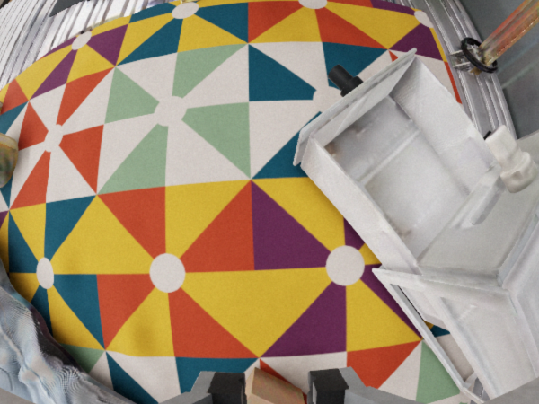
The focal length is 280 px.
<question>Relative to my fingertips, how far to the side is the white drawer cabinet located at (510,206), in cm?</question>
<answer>Right 14 centimetres.</answer>
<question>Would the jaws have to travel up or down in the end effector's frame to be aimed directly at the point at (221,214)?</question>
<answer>Up.</answer>
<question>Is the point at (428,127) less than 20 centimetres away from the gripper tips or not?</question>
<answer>No.</answer>
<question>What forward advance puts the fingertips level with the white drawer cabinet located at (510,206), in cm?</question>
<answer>Roughly 3 centimetres.</answer>
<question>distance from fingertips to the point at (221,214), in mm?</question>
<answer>Roughly 218 millimetres.</answer>
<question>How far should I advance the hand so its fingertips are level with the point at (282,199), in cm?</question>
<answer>Roughly 20 centimetres.</answer>
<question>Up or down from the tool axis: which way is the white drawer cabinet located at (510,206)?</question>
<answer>Up.</answer>
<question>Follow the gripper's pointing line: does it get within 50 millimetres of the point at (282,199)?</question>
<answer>No.</answer>
